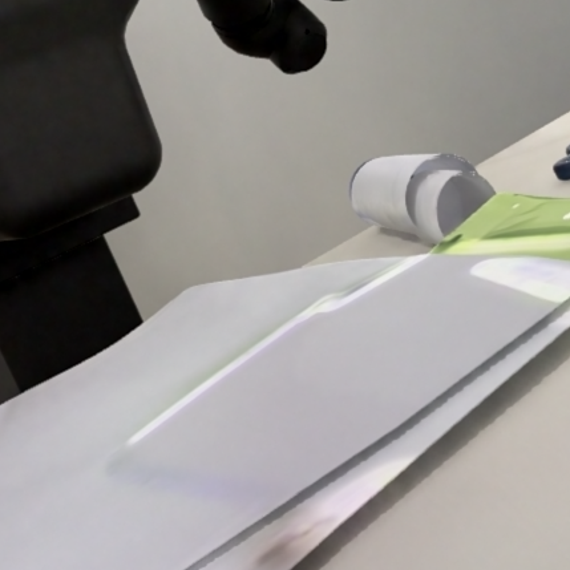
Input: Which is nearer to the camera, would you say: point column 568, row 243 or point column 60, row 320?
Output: point column 568, row 243
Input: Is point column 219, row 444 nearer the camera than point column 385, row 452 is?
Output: no
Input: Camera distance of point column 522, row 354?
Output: 36.1 centimetres
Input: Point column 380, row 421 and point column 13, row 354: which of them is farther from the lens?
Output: point column 13, row 354
